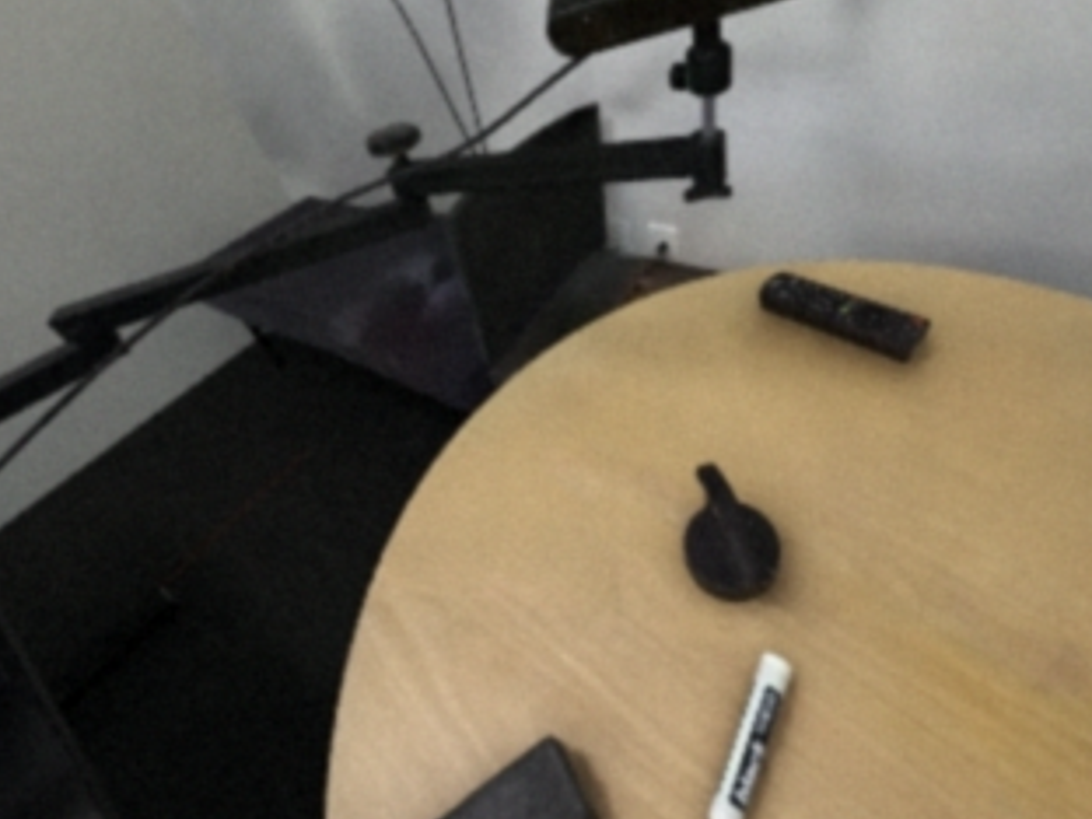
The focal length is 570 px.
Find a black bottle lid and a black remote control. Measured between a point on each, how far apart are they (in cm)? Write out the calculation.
Black bottle lid: at (729, 575), depth ≈ 39.2 cm
Black remote control: at (792, 306), depth ≈ 57.3 cm
Gap across the image ≈ 22.3 cm
Depth gap = 57.3 - 39.2 = 18.1 cm
Total distance = √(gap across the image² + depth gap²) = √(22.3² + 18.1²) = 28.7 cm
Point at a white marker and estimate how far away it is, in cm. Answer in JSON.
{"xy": [733, 792], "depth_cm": 30.9}
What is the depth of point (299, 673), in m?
1.106
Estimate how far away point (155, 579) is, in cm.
132.5
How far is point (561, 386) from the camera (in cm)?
58.2
